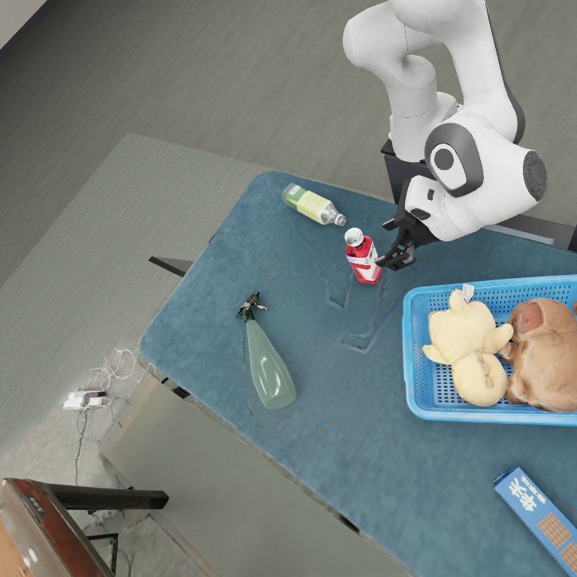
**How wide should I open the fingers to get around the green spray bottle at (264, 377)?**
About 2.9 in

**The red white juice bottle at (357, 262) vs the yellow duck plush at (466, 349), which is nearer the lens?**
The yellow duck plush

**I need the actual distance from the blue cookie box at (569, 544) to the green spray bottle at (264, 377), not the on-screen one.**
About 23.2 in

